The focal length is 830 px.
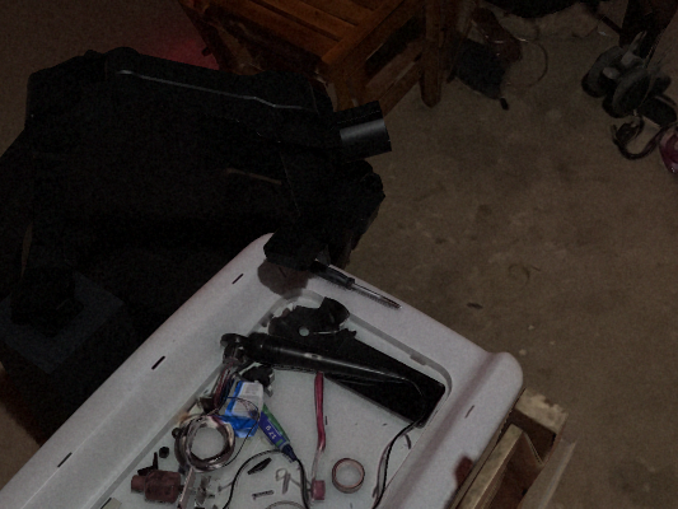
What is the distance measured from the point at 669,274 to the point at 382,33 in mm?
802

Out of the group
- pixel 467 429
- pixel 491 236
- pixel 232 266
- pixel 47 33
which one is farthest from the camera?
pixel 47 33

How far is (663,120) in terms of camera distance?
1.992m

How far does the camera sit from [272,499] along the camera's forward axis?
3.232 feet

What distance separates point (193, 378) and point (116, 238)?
0.634 meters

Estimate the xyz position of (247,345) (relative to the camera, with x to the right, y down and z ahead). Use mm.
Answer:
(-118, 117, 1065)

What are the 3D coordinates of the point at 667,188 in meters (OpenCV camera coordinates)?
(0.762, -0.152, 1.912)

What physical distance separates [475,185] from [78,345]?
1096 mm

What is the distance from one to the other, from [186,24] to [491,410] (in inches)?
65.34

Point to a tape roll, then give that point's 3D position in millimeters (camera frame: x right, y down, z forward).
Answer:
(340, 488), at (2, 276, 980)

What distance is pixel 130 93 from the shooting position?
84.7 centimetres

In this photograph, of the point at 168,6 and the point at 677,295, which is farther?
the point at 168,6

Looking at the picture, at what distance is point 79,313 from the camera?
1145mm

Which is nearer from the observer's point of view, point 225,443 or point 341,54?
point 225,443

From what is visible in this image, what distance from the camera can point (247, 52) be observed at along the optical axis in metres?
2.019

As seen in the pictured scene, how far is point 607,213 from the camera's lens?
1.877 m

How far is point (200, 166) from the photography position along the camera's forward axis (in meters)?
1.754

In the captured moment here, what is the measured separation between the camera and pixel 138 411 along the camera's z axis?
100.5 cm
